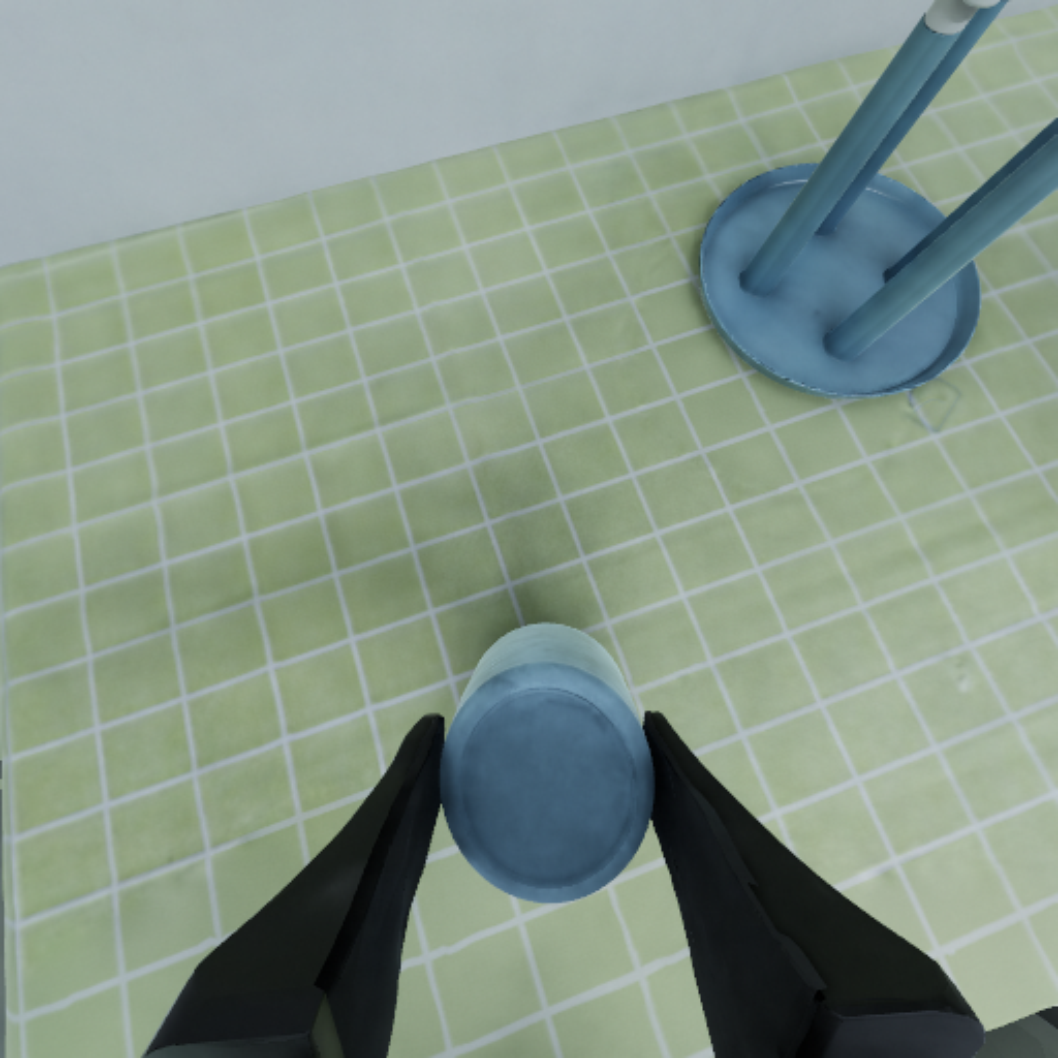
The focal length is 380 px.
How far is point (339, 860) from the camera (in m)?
0.072
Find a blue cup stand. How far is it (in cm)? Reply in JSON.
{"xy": [839, 255], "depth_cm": 26.8}
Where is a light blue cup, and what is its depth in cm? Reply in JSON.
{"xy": [550, 782], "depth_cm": 10.0}
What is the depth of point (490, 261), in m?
0.271
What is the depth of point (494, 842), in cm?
9.7
